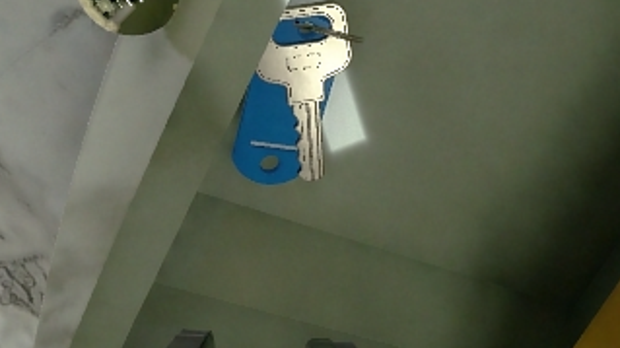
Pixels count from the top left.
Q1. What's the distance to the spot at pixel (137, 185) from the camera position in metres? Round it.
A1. The z-distance from the camera to the spot at pixel (137, 185) is 0.18 m.

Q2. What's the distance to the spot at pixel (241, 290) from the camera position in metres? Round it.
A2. The z-distance from the camera to the spot at pixel (241, 290) is 0.26 m.

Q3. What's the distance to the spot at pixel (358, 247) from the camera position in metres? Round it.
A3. The z-distance from the camera to the spot at pixel (358, 247) is 0.28 m.

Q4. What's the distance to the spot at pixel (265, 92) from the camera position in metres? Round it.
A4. The z-distance from the camera to the spot at pixel (265, 92) is 0.25 m.

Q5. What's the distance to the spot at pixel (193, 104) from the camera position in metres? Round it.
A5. The z-distance from the camera to the spot at pixel (193, 104) is 0.17 m.

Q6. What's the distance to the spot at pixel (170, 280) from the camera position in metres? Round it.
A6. The z-distance from the camera to the spot at pixel (170, 280) is 0.25 m.

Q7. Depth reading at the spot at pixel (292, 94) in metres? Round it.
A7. The photo places the spot at pixel (292, 94) at a depth of 0.25 m.

